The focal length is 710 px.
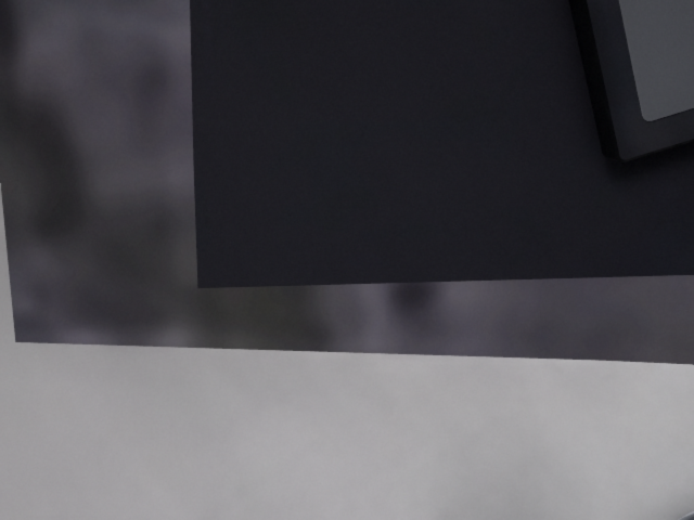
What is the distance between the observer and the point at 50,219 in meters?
0.154

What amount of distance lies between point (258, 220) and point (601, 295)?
0.258ft

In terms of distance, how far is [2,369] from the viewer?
0.163 metres

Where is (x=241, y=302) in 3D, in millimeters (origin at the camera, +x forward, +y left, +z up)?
(159, 24, -10)

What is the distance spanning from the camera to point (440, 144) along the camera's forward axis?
0.151 meters

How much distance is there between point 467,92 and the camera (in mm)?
148

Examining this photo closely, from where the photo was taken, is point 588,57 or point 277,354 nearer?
point 588,57

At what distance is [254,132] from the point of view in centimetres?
15.0

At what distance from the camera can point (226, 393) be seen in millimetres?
166

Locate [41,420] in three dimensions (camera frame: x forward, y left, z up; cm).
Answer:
(16.7, 7.2, -3.8)

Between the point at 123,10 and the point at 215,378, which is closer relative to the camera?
the point at 123,10

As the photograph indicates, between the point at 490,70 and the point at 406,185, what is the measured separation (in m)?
0.030

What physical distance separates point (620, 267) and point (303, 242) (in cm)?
7.1

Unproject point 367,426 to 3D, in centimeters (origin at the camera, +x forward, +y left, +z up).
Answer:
(16.8, -0.5, -4.0)

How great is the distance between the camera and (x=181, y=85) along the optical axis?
14.7cm

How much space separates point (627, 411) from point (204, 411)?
0.329 feet

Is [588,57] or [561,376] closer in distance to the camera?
[588,57]

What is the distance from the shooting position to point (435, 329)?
161mm

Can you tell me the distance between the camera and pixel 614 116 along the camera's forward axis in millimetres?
141

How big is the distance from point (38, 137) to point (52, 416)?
0.065m
